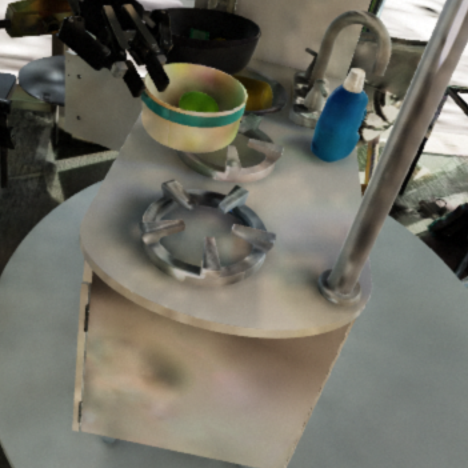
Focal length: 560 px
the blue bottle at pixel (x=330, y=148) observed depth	72.6 cm
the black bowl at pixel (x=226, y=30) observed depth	91.9 cm
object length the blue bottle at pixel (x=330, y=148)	10.1 cm
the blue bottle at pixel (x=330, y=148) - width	5.7 cm
